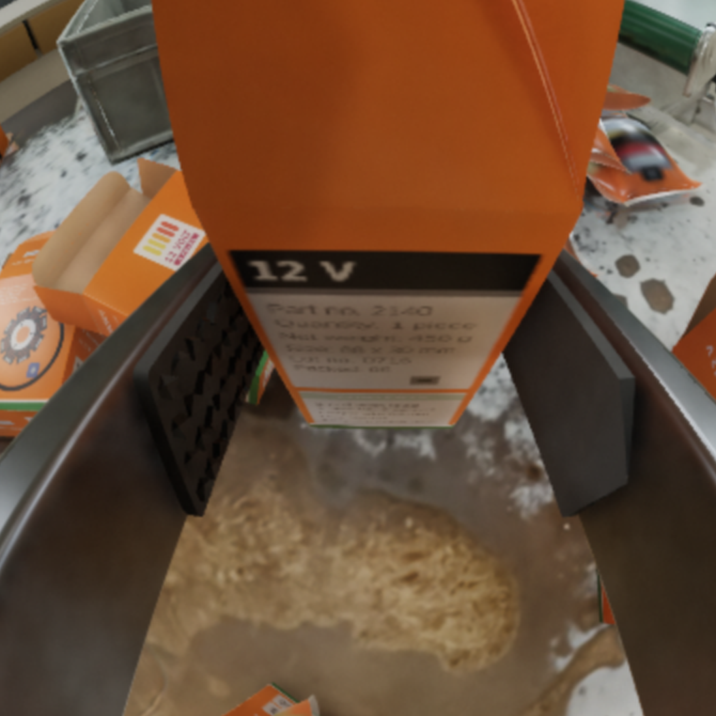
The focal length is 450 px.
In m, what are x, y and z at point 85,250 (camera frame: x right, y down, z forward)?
(-0.181, -0.062, 0.254)

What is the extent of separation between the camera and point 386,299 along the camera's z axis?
6.6 cm

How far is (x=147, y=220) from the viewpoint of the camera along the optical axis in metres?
0.23

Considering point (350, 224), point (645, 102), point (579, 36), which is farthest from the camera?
point (645, 102)

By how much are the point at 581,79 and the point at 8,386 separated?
1.005ft

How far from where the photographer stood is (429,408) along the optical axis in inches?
4.73

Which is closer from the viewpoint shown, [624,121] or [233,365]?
[233,365]

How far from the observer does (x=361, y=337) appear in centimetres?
7.9

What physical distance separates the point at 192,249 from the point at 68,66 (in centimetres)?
26.3

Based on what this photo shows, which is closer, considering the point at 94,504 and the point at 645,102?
the point at 94,504

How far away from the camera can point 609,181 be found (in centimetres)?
28.1

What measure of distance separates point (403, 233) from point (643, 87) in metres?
0.51

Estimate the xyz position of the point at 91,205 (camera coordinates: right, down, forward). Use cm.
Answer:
(-18.0, -9.3, 25.2)

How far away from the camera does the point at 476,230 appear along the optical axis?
0.05m

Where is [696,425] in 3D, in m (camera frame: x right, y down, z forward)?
(0.030, 0.008, 0.033)

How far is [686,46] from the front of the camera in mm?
213

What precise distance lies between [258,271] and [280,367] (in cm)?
3.7

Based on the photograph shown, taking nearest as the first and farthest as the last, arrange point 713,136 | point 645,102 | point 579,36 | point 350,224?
point 579,36 → point 350,224 → point 645,102 → point 713,136

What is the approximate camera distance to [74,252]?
0.25 metres

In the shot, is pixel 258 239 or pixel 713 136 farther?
pixel 713 136

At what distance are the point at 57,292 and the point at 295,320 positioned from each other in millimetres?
203

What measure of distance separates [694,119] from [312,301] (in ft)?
1.63

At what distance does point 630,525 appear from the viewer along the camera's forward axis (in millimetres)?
41
